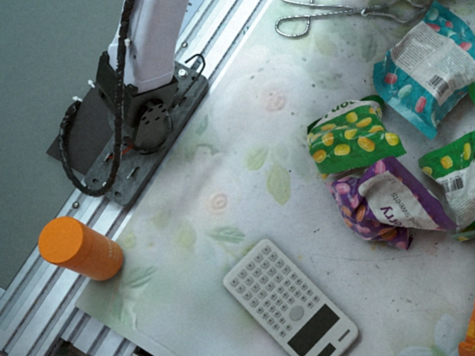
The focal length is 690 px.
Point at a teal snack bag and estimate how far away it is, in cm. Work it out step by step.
Location: (451, 65)
Endpoints: (401, 39), (462, 97)
Size in the image = sqrt((462 - 401)^2 + (97 - 39)^2) = 84 px
Physical size ≈ 10.7 cm
Depth = focal length * physical size / size in the image = 690 * 10.7 / 84 = 87.9 cm
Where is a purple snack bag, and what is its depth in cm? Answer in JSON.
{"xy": [372, 212], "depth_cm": 79.2}
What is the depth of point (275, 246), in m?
0.848
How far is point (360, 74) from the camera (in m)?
0.922
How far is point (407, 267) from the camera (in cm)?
84.0
